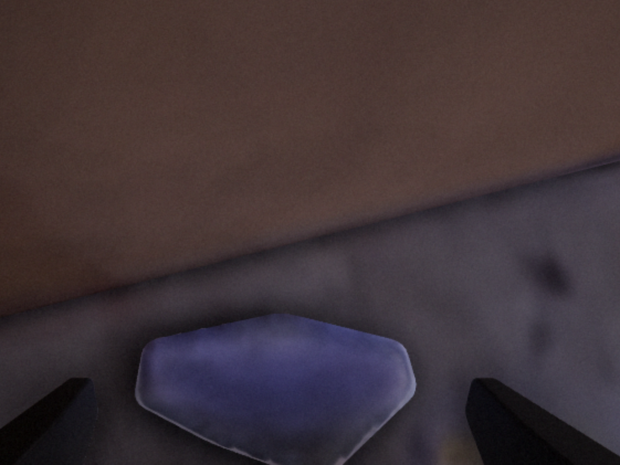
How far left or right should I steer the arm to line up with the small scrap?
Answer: Close to 9 mm to the right.
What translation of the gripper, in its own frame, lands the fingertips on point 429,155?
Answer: It's 31 mm to the right, 48 mm up and 18 mm forward.
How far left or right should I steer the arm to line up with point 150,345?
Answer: Close to 31 mm to the left.
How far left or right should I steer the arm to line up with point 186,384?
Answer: Close to 22 mm to the left.
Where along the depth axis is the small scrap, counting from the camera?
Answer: Looks like 97 mm.
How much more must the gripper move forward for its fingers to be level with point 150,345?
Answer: That'd be 15 mm.
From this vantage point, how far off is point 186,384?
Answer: Looks like 97 mm.
